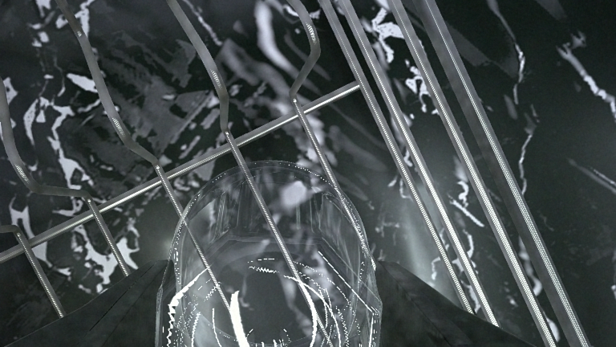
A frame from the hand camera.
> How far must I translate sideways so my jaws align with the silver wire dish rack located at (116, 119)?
Left by 4.2 cm
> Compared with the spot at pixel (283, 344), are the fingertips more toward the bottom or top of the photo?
Top
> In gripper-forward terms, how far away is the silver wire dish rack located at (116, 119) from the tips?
4.8 cm
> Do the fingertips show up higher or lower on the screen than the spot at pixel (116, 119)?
Lower
